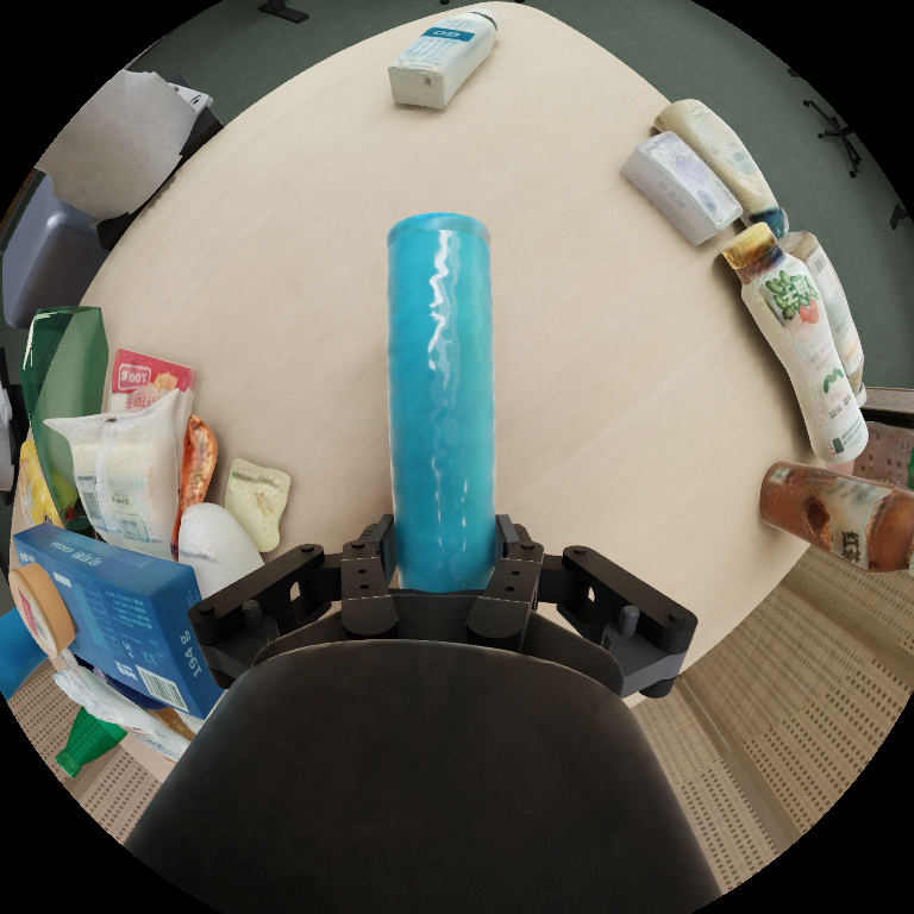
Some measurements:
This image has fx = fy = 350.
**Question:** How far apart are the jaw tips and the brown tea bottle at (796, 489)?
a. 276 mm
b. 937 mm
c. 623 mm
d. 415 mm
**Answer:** a

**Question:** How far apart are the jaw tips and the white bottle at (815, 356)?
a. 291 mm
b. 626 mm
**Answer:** a

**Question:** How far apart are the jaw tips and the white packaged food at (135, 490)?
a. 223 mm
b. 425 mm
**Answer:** a

